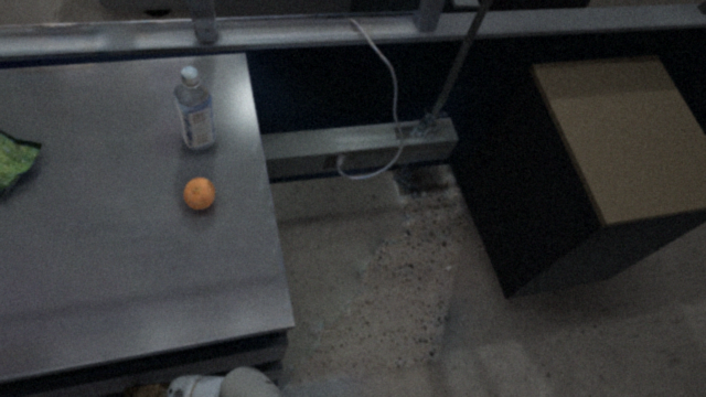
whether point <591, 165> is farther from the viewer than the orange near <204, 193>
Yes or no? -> Yes.
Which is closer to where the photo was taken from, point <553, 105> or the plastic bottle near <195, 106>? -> The plastic bottle near <195, 106>.
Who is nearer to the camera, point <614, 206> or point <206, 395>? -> Point <206, 395>.
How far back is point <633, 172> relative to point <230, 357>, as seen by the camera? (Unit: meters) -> 0.35 m.
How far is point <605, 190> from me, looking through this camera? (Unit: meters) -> 1.38 m.
